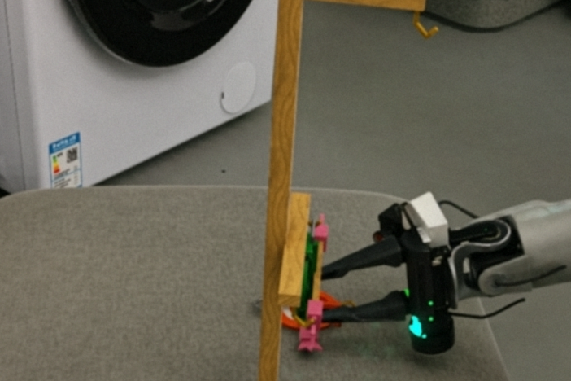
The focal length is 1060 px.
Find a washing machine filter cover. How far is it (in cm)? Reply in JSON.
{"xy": [237, 93], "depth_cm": 199.3}
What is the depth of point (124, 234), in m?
1.105
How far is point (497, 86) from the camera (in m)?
2.338
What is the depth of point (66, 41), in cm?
159.4
